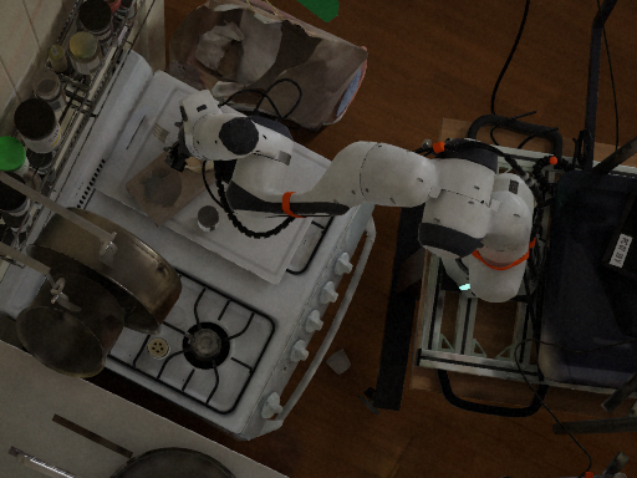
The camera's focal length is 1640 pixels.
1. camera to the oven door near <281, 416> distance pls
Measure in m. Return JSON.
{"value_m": 3.62}
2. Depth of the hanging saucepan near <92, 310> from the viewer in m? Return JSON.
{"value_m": 2.56}
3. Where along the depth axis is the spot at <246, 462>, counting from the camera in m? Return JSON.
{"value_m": 2.71}
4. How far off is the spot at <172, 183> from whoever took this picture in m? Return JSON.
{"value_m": 3.45}
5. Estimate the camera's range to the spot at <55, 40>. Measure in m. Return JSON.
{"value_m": 2.74}
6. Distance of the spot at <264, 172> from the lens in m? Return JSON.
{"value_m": 3.03}
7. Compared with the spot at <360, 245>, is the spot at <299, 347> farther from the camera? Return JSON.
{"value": false}
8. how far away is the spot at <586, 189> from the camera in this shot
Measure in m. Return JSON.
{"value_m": 3.44}
